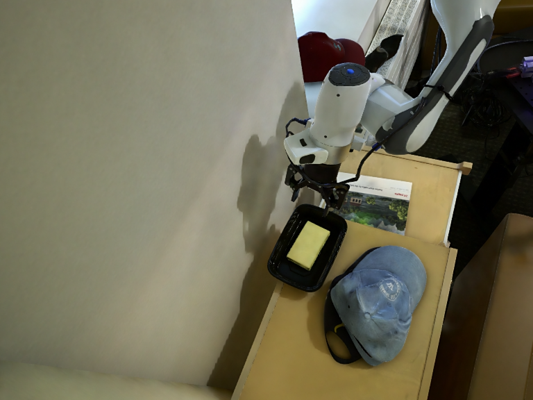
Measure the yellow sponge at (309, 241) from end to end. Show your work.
True size ≈ 11.7 cm
Endpoints: (297, 264), (318, 226)
Apparent size = √((318 − 297)² + (264 − 226)²) = 43 px
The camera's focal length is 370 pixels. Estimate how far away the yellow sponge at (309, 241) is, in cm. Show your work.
Depth = focal length × true size / apparent size = 370 × 11.7 / 43 = 100.7 cm
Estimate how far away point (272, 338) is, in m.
0.902
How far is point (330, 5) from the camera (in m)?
1.389
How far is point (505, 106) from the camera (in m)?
1.087
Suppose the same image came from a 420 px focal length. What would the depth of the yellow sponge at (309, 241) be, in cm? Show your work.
Depth = focal length × true size / apparent size = 420 × 11.7 / 43 = 114.3 cm
